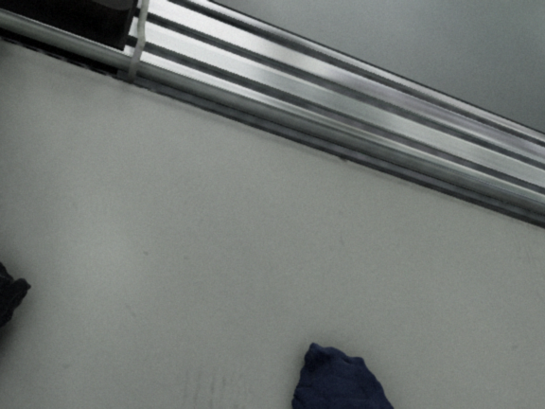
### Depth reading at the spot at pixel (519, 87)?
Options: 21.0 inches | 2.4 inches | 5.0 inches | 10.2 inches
21.0 inches

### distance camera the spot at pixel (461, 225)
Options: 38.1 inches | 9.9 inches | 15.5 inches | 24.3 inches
15.5 inches

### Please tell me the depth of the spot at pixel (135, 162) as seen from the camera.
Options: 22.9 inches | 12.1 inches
12.1 inches

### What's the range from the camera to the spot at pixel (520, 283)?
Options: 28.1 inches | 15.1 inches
15.1 inches

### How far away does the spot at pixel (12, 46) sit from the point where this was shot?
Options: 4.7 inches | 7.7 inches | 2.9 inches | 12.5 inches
12.5 inches

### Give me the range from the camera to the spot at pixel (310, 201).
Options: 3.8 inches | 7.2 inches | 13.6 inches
13.6 inches

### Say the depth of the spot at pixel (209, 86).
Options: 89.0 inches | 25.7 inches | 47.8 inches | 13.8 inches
13.8 inches

